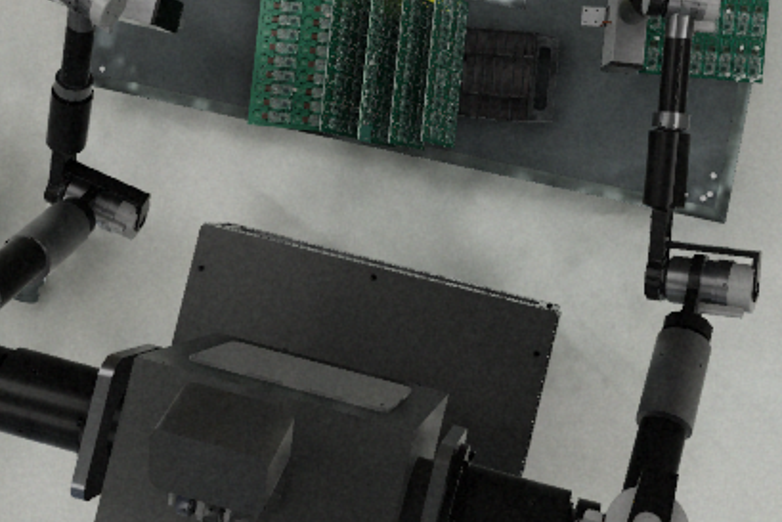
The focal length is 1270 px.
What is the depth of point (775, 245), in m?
2.021
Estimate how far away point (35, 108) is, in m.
2.190
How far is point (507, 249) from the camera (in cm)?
207.3
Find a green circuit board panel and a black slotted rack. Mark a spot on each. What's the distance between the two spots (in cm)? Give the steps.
Green circuit board panel: at (696, 56), depth ≈ 189.1 cm
Black slotted rack: at (528, 113), depth ≈ 189.3 cm
Gap across the image ≈ 26.4 cm
Depth gap = 189.3 − 189.1 = 0.2 cm
Total distance = √(gap across the image² + depth gap²) = √(26.4² + 0.2²) = 26.4 cm
